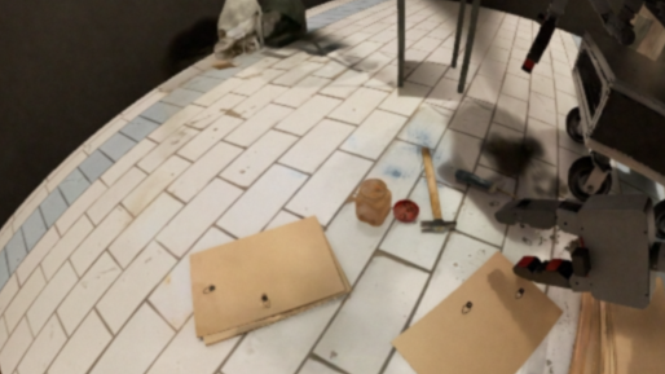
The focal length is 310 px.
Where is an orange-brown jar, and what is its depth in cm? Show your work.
Location: (370, 212)
Edge pixels: (373, 178), (373, 226)
Span in pixels = 226 - 178 = 48 px
Actual span ~ 10.7 cm
Distance from the camera = focal length * actual span / span in pixels = 310 * 10.7 / 48 = 69.1 cm
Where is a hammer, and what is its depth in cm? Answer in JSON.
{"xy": [435, 202], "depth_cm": 72.3}
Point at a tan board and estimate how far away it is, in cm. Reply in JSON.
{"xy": [250, 287], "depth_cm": 60.2}
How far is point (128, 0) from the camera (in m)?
1.00
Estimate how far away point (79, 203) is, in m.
0.82
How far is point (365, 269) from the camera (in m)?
0.64
